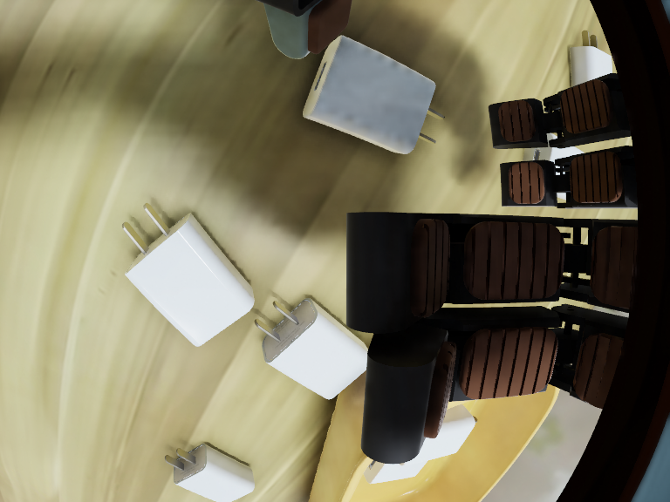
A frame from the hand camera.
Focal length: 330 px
### Measure the spot at 570,261 to the white plug seen at 352,70, straight line. Give it in centimetres. Number only.
9.9

### Measure the spot at 36,172 to the spot at 464,77, straight line. Give it in centimetres. Number only.
21.8

### Measure the spot at 321,325 to the spot at 507,24, straight line. Give it in centimetres. Number only.
20.1

